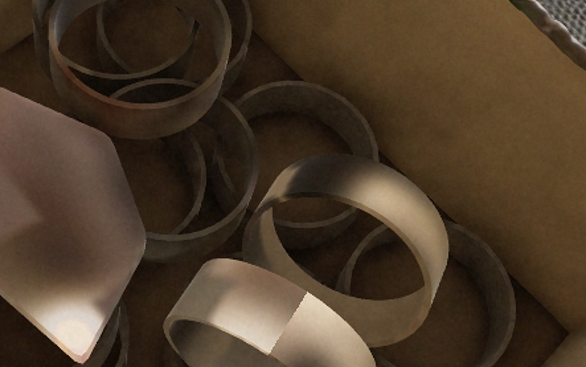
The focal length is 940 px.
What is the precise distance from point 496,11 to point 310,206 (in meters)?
0.148

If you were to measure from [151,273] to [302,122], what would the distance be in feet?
0.399

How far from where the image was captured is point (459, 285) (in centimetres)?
48.8

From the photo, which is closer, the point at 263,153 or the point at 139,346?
the point at 139,346

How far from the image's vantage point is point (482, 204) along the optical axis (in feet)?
1.571

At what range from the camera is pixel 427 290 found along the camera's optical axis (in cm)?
37.9

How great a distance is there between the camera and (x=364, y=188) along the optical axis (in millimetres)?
373

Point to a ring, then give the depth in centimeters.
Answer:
(371, 176), 37.9 centimeters

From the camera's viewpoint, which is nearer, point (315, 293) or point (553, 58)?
point (553, 58)

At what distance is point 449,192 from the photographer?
19.44 inches

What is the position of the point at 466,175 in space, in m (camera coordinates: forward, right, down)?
(0.474, 0.086, -0.004)

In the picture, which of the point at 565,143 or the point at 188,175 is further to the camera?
the point at 188,175

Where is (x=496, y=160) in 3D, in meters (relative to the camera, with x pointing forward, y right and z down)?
(0.451, 0.096, -0.011)

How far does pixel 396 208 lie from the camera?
0.372m

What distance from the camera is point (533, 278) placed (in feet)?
1.584

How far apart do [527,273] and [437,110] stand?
0.096 m

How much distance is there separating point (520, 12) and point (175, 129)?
0.157 meters

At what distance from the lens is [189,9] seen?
45.4cm
